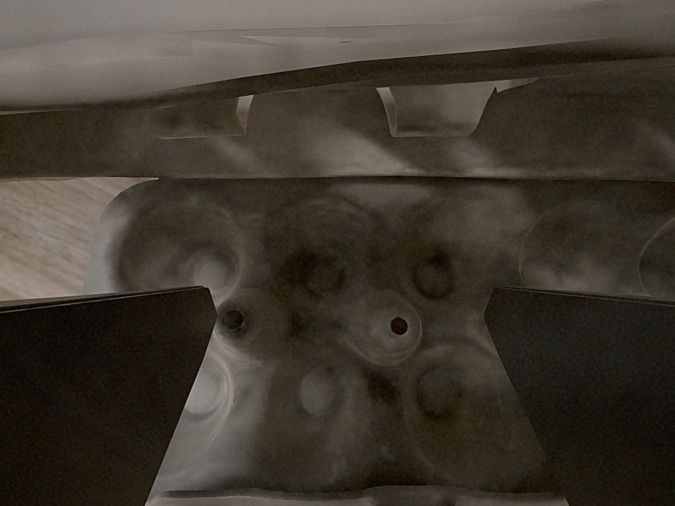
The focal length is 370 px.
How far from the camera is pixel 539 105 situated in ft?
0.384

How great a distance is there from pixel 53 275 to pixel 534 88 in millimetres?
197

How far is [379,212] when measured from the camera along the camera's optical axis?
13.0 cm

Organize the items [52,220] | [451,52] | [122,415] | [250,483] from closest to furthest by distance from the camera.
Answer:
[451,52] → [122,415] → [250,483] → [52,220]

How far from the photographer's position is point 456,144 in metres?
0.122

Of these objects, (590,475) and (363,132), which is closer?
(590,475)

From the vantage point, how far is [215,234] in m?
0.150

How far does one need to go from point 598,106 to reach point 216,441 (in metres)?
0.162

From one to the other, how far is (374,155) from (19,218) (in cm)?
15.9

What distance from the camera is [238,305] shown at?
0.107 metres

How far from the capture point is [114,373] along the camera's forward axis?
57 millimetres

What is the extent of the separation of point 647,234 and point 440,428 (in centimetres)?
10.6

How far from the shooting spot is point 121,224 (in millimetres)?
127

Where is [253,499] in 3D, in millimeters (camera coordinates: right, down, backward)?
(-19, 57, -84)

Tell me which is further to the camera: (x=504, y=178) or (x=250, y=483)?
(x=504, y=178)

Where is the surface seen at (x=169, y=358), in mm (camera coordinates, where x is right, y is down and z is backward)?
(-34, 21, -74)

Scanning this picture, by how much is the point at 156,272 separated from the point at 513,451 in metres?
0.141

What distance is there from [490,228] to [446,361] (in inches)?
2.15

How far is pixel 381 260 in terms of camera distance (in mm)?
140

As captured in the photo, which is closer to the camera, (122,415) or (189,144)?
(122,415)

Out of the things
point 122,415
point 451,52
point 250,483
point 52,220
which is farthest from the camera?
point 52,220

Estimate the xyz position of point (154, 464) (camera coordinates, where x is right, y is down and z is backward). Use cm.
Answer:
(-3.5, 4.0, -7.0)

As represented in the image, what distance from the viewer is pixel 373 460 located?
4.34 inches
